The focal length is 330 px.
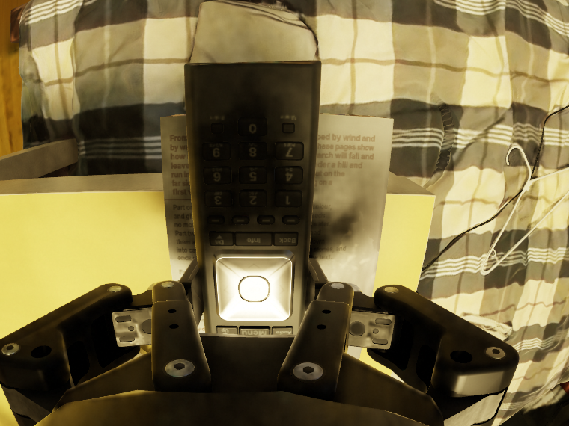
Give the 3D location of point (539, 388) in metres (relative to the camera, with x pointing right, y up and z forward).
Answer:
(0.927, -0.612, 0.807)

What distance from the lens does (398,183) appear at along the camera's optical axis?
0.209 metres

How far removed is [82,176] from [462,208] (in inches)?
27.15

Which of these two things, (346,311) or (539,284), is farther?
(539,284)

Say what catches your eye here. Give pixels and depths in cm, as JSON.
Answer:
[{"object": "white clothes hanger", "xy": [529, 182], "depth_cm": 61.5}, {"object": "black remote control", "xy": [276, 121], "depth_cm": 11.7}]

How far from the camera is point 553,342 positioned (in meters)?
0.744

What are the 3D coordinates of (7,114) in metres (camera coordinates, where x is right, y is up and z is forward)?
(-1.279, 0.475, 1.096)

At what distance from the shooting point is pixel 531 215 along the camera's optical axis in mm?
652

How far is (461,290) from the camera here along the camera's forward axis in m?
0.717

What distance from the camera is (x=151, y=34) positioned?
0.467 metres

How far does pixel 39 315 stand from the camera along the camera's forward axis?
0.201 metres

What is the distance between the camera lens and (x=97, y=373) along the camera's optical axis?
0.086 m

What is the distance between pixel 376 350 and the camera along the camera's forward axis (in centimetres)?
10.9

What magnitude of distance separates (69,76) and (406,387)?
68.8 cm

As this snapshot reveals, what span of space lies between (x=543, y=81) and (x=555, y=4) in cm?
22.7

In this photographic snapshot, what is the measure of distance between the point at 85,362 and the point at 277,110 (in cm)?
10.9

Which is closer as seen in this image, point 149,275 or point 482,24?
point 149,275
